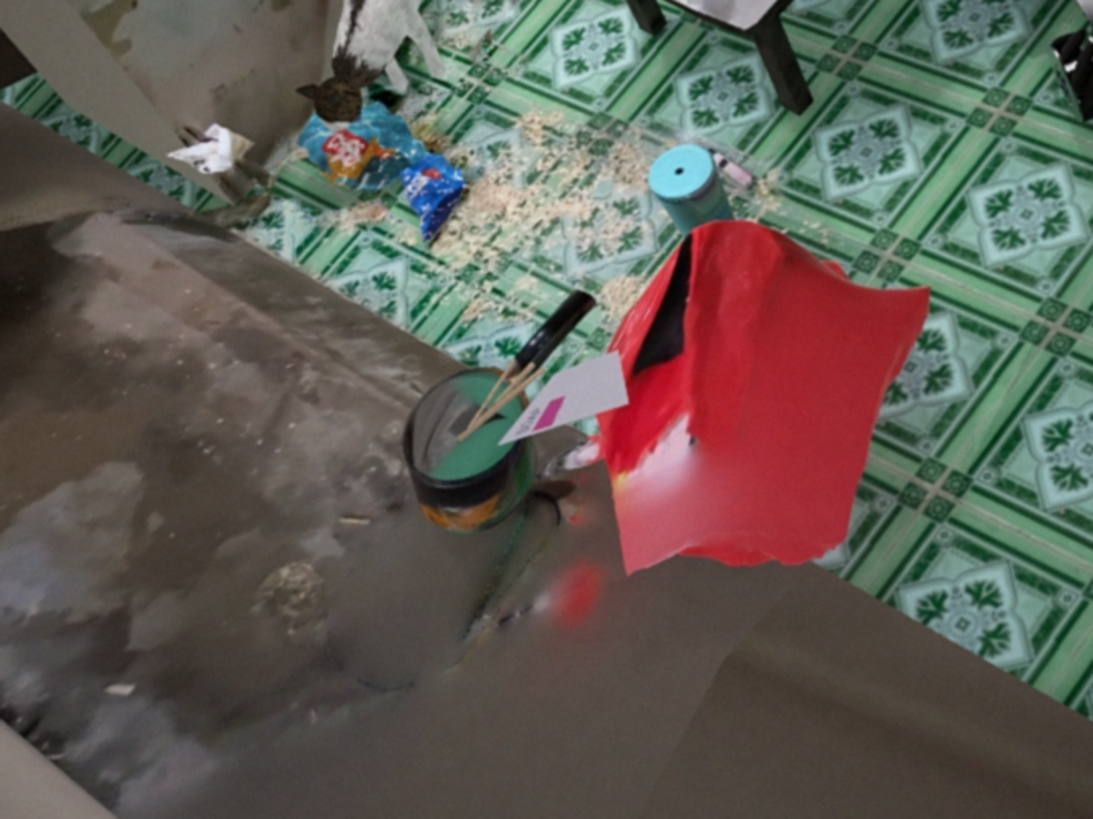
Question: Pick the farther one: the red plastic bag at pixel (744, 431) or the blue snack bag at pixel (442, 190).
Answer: The blue snack bag.

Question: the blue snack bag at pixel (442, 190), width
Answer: 0.11 meters.

